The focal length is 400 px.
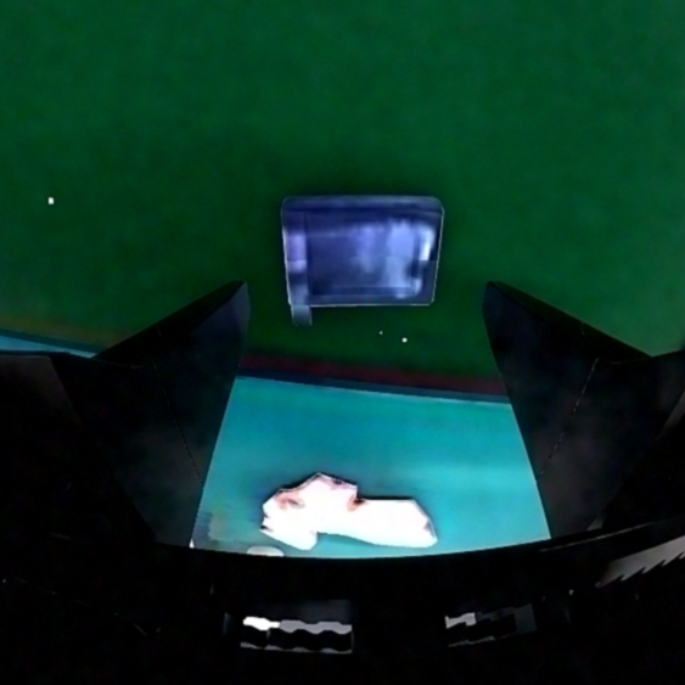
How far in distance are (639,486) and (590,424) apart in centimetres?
1.6

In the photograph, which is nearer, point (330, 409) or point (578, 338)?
point (578, 338)

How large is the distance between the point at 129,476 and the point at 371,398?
0.388ft

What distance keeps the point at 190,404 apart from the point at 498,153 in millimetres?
113

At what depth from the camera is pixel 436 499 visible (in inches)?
8.61

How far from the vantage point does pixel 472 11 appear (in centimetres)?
8.2

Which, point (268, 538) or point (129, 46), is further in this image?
point (268, 538)

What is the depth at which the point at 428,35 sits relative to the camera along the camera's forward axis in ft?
0.286

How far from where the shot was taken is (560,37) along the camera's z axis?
0.083 m

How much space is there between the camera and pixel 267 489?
0.208 meters

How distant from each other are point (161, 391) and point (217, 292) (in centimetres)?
3.9

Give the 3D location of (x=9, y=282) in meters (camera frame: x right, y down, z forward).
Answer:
(-0.147, -0.025, 0.130)

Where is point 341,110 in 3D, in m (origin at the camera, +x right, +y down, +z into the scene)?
(0.000, -0.067, 0.102)

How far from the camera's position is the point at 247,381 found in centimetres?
15.7

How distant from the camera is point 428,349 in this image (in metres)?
0.157

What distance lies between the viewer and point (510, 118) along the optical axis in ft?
0.334

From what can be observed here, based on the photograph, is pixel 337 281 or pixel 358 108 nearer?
pixel 358 108
